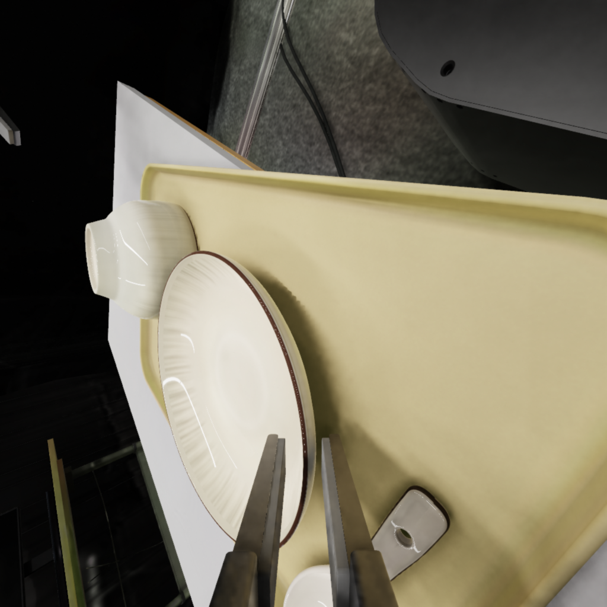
Left or right of the gripper: pixel (527, 10)? Reply in plain English.
Hmm, right.
Looking at the image, is pixel (560, 59) situated on the gripper's left or right? Reply in plain English.
The answer is right.
You're trying to reach pixel (255, 301). Move left or right? Reply in plain English.
Left for pixel (255, 301).
How far is pixel (255, 301) beyond where the jaws currently end, along the gripper axis? Reply in plain English.
5.6 cm along the approach axis.
How far does the hand have to reach forward to get level with pixel (527, 10)? Reply in plain English.
13.4 cm along the approach axis.
Homework: in the wrist camera image, how far above or below the gripper axis is pixel (560, 59)? Reply in plain English.
Estimate: 23.8 cm up.
